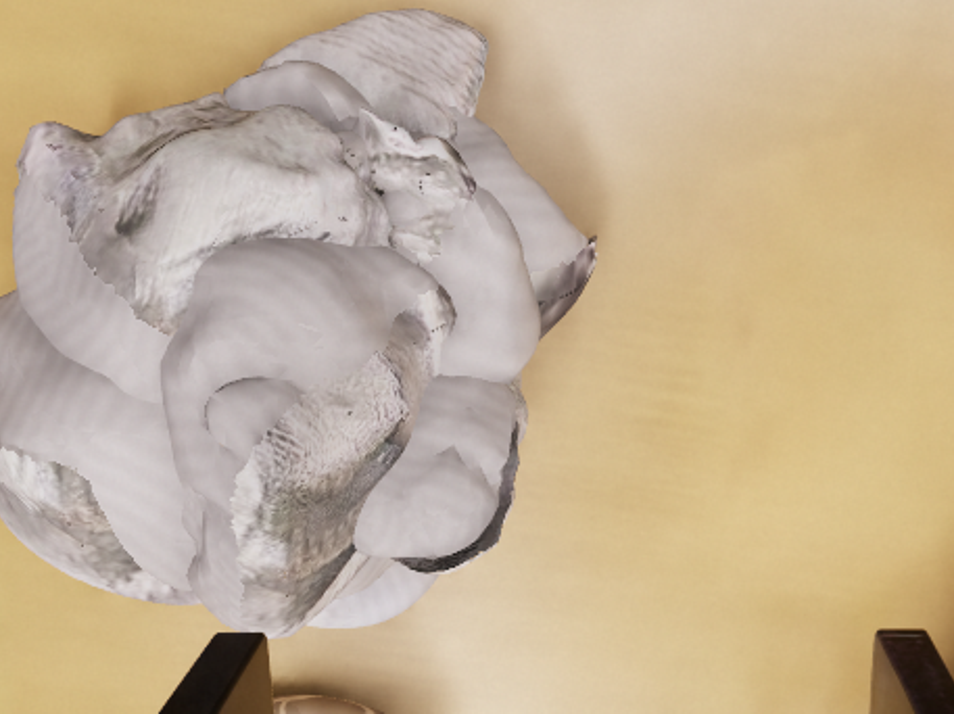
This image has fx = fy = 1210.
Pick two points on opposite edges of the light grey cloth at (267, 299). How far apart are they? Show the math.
True span ≈ 19.1 cm
Opposite edges: (164, 602), (365, 14)
Span in pixels = √((365 - 164)² + (602 - 14)²) = 621 px
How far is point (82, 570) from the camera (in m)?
0.34
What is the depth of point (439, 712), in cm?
46.6
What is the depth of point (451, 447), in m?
0.34
